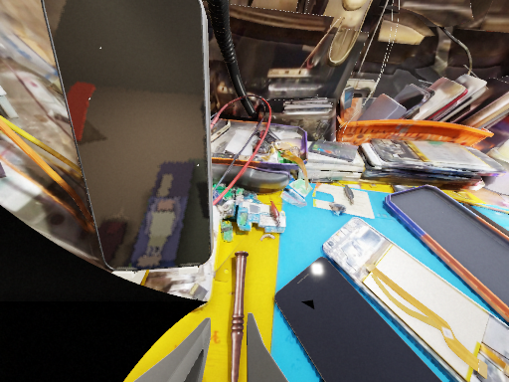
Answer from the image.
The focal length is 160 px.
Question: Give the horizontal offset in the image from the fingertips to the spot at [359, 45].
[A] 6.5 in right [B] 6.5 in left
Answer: [A]

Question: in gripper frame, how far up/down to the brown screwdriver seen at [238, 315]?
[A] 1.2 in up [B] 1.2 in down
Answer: [B]

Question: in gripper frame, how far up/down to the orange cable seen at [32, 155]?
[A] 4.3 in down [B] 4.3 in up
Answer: [B]

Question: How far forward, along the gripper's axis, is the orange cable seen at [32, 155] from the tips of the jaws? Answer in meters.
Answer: 0.009 m

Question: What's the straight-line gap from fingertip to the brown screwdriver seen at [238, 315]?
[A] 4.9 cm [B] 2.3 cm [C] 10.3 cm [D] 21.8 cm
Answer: [A]

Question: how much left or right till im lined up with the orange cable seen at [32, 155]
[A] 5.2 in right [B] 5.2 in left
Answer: [B]

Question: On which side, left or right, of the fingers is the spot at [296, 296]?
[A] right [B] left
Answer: [A]

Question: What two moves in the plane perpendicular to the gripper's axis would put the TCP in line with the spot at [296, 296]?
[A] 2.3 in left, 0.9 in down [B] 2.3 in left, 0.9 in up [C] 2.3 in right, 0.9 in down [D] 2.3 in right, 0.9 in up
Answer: [C]

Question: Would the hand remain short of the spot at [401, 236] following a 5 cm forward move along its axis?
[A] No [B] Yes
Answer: [B]

